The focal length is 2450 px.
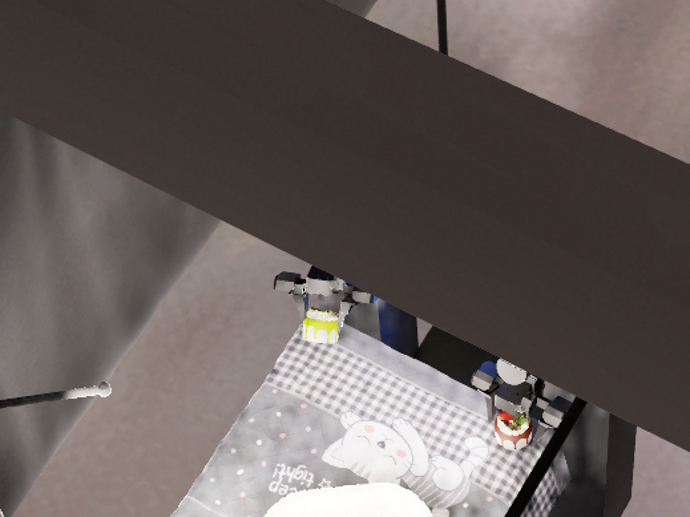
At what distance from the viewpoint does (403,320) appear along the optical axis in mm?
4956

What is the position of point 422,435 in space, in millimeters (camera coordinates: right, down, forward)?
(139, 318, 4402)

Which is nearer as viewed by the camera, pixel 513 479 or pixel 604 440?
pixel 513 479

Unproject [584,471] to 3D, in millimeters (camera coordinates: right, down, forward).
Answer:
(474, 421, 4855)

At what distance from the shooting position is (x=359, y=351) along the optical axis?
450.7 centimetres

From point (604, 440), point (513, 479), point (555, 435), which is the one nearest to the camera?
point (555, 435)

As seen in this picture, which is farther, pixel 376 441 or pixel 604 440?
pixel 604 440

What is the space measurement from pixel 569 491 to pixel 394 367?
0.66 meters

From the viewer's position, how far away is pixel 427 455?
14.363 ft

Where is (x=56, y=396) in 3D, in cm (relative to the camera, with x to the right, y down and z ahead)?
(-46.5, 22.3, 394.3)

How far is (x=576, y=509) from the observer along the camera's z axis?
16.416 feet

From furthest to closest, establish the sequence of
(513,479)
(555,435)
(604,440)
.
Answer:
1. (604,440)
2. (513,479)
3. (555,435)

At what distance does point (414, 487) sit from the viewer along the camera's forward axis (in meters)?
4.34

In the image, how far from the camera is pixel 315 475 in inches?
171.99

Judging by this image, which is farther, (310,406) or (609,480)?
(609,480)

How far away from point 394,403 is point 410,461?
0.12 meters

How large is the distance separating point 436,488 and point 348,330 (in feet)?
1.21

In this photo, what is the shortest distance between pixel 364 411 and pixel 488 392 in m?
0.24

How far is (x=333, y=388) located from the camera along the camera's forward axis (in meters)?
4.46

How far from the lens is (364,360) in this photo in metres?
4.50

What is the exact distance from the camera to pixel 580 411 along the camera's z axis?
2.90m

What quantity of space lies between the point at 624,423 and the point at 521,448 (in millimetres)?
469

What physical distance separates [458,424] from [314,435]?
259 mm
